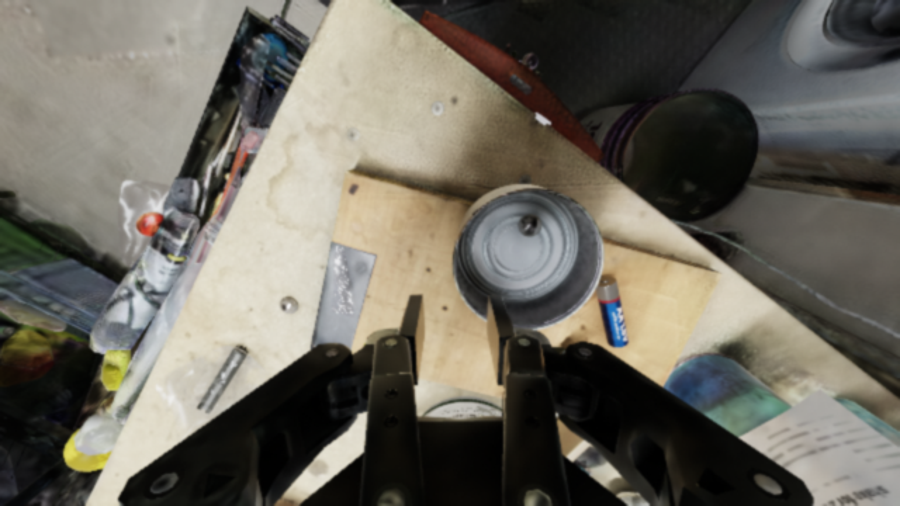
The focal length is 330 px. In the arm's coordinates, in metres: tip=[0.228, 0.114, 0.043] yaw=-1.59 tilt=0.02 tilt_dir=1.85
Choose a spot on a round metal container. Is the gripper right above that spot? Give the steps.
Round metal container: pixel (497, 253)
Going straight down, the gripper lands at: (455, 282)
Gap right in the image ≈ 0.028 m
Gap up in the image ≈ 0.008 m
Image right, in the arm's axes = (cos(yaw), sin(yaw)) = (cos(-1.59), sin(-1.59)) = (-0.019, -1.000)
Image up, in the arm's axes = (-sin(yaw), cos(yaw)) = (1.000, -0.019)
Move = gap right × image right + gap up × image up = 0.028 × (-0.019, -1.000) + 0.008 × (1.000, -0.019) = (0.007, -0.028) m
New position = tip + move = (0.228, 0.114) + (0.007, -0.028) = (0.235, 0.086) m
Length of the move = √(0.007² + (-0.028)²) = 0.029 m
Lined up (within 0.02 m)? 0.029 ≥ 0.02, so no
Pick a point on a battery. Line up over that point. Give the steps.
Battery: pixel (608, 291)
Going straight down, the gripper lands at: (455, 282)
Gap right in the image ≈ 0.099 m
Gap up in the image ≈ -0.015 m
Image right, in the arm's axes = (cos(yaw), sin(yaw)) = (cos(-1.59), sin(-1.59)) = (-0.019, -1.000)
Image up, in the arm's axes = (-sin(yaw), cos(yaw)) = (1.000, -0.019)
Move = gap right × image right + gap up × image up = 0.099 × (-0.019, -1.000) + (-0.015) × (1.000, -0.019) = (-0.017, -0.099) m
New position = tip + move = (0.228, 0.114) + (-0.017, -0.099) = (0.211, 0.015) m
Length of the move = √((-0.017)² + (-0.099)²) = 0.100 m
Lined up already (within 0.02 m)? 0.100 ≥ 0.02, so no
